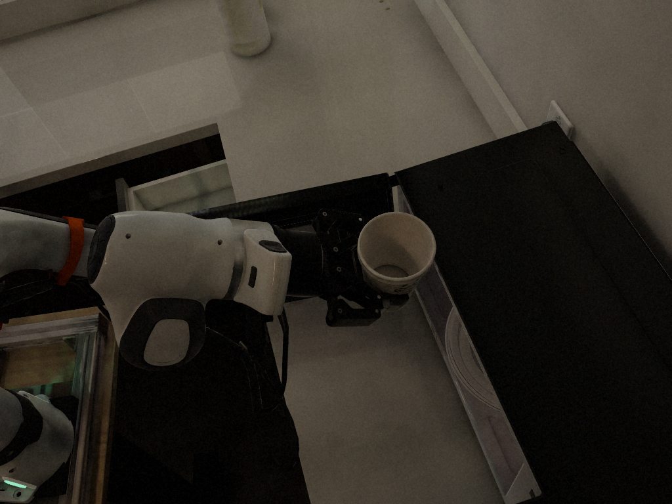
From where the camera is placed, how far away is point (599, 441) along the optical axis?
2.296 ft

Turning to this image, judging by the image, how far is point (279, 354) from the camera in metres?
1.139

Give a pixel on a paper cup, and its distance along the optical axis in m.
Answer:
(395, 254), 0.769 m

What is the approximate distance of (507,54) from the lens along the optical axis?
3.966 ft

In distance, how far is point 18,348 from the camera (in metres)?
1.229

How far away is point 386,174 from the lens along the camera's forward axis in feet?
3.120

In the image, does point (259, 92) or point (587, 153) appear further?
point (259, 92)

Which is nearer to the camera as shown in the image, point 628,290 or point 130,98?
point 628,290

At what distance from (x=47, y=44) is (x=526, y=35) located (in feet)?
4.435

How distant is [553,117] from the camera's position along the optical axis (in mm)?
1079

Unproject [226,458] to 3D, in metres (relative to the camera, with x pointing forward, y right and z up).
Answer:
(1.913, -0.346, -0.653)

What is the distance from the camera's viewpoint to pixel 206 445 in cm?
194.4

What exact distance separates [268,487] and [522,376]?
51.65 inches

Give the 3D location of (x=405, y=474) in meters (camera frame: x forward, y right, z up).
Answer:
(0.997, 0.115, -0.366)

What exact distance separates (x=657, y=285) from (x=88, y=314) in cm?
105.6

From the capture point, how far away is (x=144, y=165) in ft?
5.106

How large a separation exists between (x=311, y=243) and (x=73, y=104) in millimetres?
1199

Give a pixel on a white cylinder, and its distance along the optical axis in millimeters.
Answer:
(251,39), 1559 millimeters

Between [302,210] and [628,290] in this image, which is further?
[302,210]
